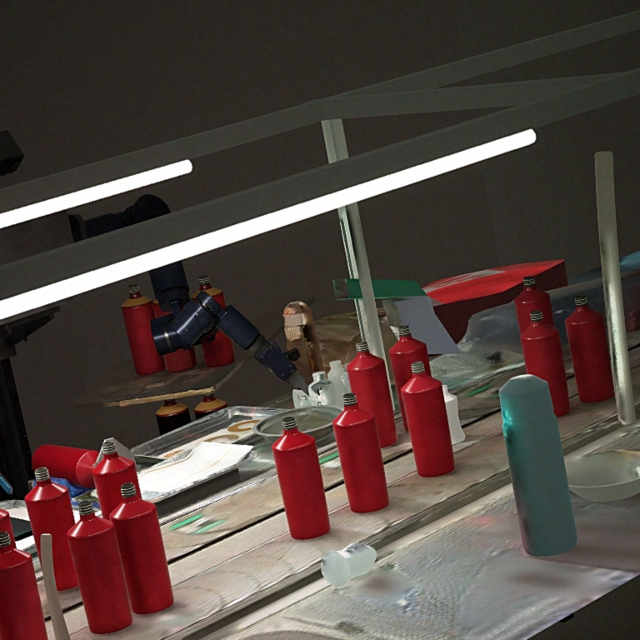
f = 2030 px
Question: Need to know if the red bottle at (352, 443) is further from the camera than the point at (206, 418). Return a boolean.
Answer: false

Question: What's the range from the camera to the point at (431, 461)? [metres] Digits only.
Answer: 3.78

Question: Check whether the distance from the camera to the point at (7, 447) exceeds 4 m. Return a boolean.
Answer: true

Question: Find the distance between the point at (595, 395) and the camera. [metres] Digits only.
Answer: 4.09

